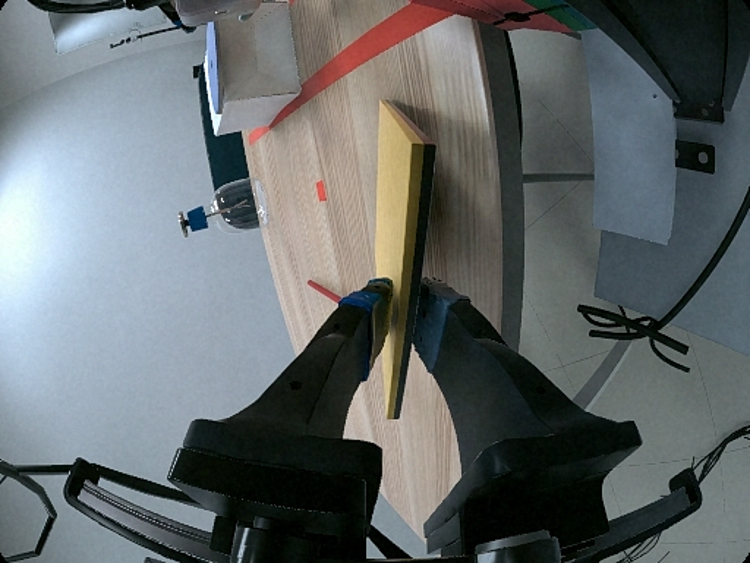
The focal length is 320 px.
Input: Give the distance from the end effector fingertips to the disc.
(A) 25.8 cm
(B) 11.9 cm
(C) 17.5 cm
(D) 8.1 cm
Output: A
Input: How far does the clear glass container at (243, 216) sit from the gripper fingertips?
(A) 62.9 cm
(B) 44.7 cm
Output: B
